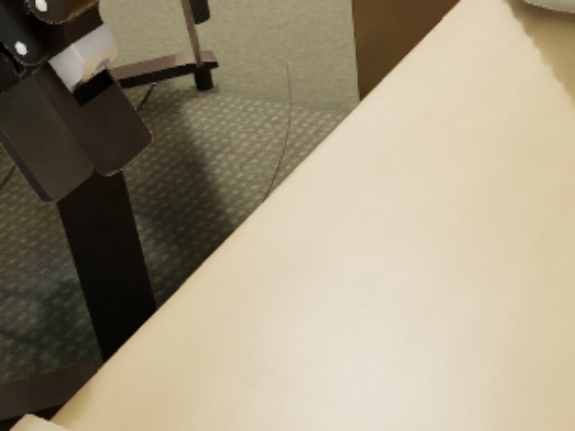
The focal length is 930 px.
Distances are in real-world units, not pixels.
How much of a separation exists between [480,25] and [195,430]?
0.21 metres

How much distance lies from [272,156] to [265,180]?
89 mm

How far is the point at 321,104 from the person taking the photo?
6.408ft

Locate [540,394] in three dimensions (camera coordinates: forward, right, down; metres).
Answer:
(0.191, 0.051, 0.036)

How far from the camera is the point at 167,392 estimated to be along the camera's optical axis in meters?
0.20

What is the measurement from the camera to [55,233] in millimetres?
1650

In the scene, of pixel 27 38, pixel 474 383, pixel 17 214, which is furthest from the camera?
pixel 17 214

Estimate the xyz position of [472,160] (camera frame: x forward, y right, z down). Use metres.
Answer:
(0.270, 0.053, -0.016)

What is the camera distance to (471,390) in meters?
0.19

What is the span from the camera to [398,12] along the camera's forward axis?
0.62 m

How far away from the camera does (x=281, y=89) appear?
80.24 inches

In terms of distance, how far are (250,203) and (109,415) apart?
4.784 feet

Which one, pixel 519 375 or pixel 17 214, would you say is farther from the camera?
pixel 17 214

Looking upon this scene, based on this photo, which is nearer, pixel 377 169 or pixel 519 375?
pixel 519 375

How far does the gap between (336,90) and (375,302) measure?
1800 millimetres

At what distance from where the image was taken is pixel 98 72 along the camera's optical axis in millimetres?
273

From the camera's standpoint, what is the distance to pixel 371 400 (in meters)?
0.20

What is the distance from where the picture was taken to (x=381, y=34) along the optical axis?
639mm

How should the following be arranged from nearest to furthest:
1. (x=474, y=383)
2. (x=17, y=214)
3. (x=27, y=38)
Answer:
1. (x=474, y=383)
2. (x=27, y=38)
3. (x=17, y=214)

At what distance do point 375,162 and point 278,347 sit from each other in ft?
0.27

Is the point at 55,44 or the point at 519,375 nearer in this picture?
the point at 519,375

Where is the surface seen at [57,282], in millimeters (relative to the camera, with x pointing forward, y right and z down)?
(1523, -382, 111)

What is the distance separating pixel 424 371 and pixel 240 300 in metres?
0.05
